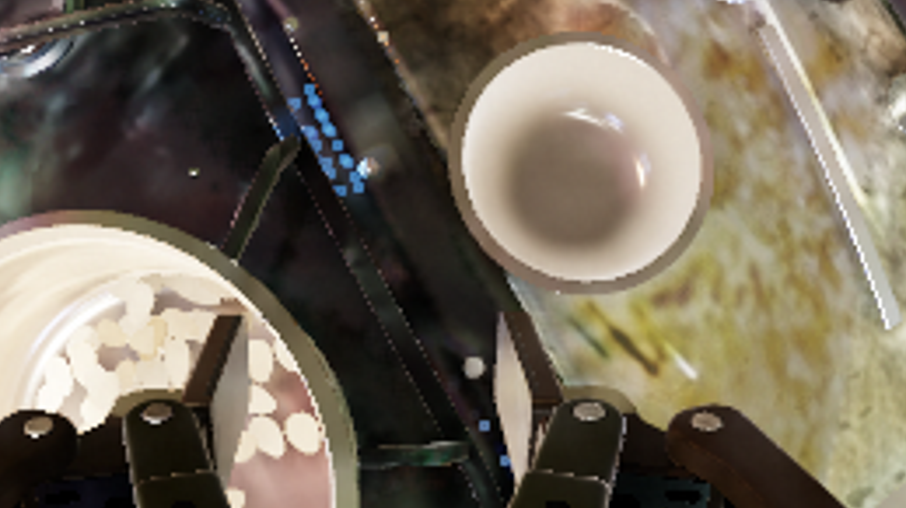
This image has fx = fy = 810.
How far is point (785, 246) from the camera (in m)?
0.39
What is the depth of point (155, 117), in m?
0.44
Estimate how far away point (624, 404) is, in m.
0.13
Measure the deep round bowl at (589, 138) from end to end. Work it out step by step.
Real size ≈ 12.2 cm
Edges: (448, 162), (713, 162)
Size in the image = 713 - 448 = 265 px
